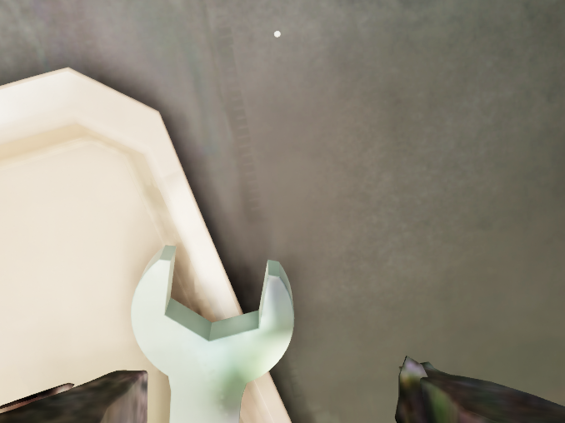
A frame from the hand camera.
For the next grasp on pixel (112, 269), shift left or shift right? left
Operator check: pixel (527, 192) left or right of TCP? right
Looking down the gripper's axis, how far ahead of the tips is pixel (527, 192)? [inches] about 3.5in
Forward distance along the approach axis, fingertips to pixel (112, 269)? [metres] about 0.070m
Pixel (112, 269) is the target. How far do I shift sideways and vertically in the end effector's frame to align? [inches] left: 1.6in, down: 0.5in
